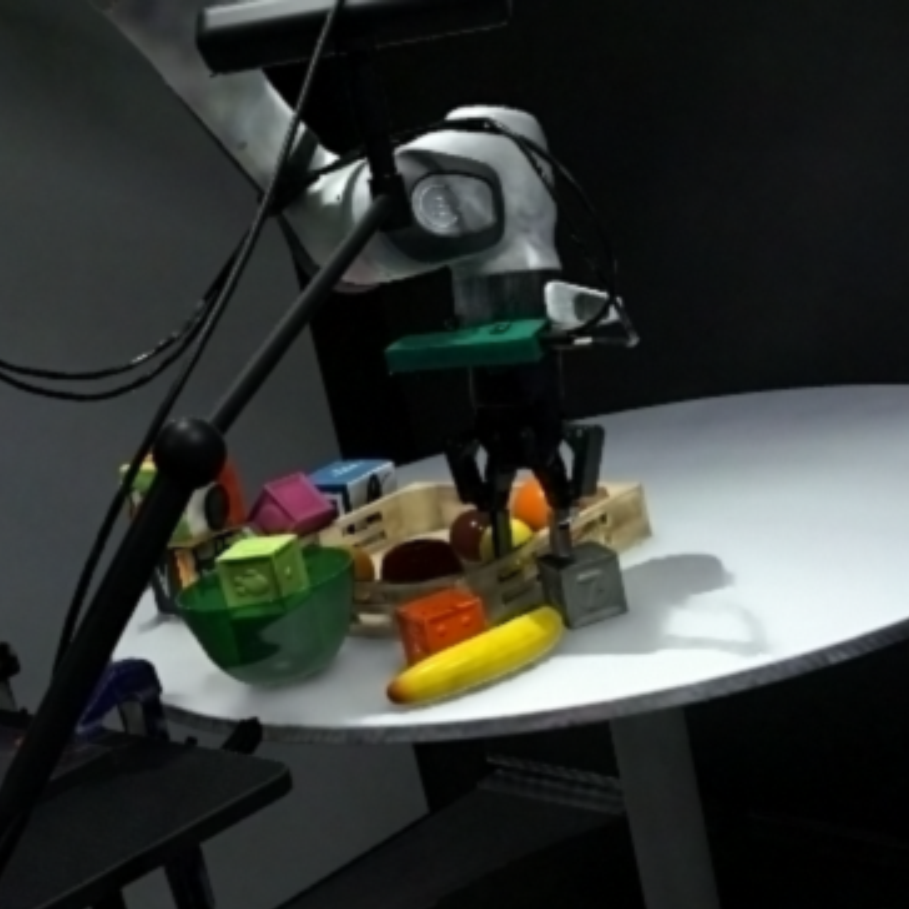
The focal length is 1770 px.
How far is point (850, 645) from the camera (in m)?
1.325
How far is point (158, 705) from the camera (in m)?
1.287
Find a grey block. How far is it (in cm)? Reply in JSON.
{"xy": [570, 593], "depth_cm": 146.3}
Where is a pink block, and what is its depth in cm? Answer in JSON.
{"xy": [288, 510], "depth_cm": 171.1}
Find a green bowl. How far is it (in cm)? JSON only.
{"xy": [275, 640], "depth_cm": 143.9}
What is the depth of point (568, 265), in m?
2.592
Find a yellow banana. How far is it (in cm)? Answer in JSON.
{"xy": [488, 660], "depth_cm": 137.1}
